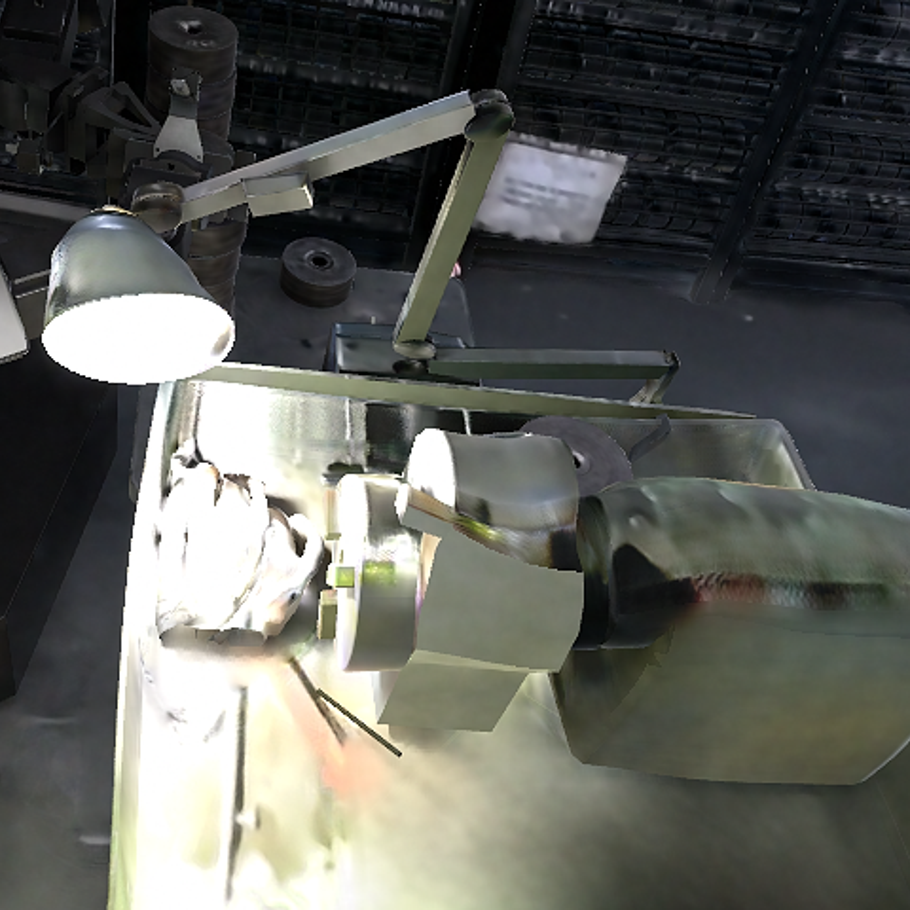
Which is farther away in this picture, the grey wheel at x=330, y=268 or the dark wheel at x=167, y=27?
The grey wheel, it's more distant.
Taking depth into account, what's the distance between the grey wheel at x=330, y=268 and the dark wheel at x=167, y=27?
Approximately 36.5 cm.
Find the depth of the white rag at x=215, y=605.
Maybe 70.6 cm.
